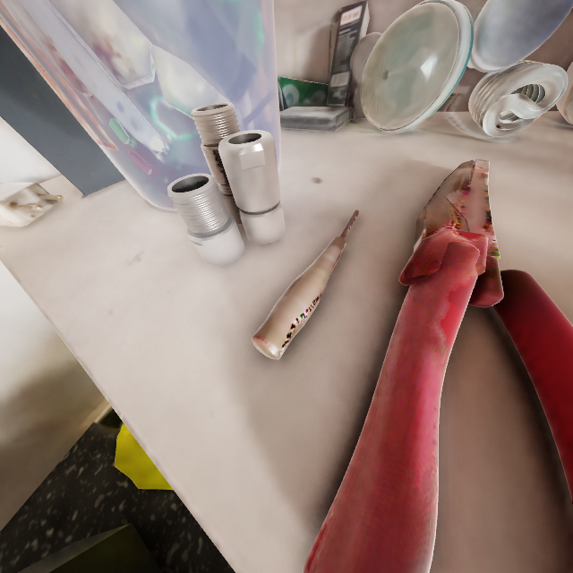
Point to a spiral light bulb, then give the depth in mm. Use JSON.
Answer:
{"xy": [511, 97], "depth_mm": 149}

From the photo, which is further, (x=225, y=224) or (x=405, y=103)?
(x=405, y=103)

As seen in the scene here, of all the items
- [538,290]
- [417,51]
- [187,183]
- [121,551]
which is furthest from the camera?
[121,551]

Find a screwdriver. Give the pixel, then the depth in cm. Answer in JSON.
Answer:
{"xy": [271, 343], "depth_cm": 6.0}

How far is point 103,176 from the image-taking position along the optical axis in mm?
189

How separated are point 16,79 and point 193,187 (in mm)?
222

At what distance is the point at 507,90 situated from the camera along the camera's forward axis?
152 millimetres

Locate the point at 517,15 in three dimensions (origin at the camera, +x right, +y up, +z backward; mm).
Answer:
(176, 206, -135)

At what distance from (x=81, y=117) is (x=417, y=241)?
204mm

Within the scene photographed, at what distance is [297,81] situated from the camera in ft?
0.948

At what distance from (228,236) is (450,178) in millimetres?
147

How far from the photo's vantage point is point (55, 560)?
22.0 cm

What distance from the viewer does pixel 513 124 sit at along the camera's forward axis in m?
0.164

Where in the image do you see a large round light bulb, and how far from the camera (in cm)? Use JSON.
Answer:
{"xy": [430, 37], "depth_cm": 14.3}

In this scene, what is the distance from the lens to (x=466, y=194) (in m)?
0.103

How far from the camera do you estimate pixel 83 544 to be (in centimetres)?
24.7

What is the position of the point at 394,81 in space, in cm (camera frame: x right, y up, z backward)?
(9.8, 18.8, -16.1)

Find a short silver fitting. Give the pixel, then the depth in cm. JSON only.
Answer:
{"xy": [203, 198], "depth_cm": 7.7}

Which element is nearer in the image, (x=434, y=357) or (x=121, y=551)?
(x=434, y=357)

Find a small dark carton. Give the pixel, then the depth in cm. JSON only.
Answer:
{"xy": [348, 25], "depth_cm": 21.2}

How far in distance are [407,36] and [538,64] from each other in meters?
0.108

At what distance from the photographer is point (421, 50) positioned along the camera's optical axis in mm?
147

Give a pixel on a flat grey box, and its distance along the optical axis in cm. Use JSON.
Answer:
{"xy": [330, 123], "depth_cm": 22.9}
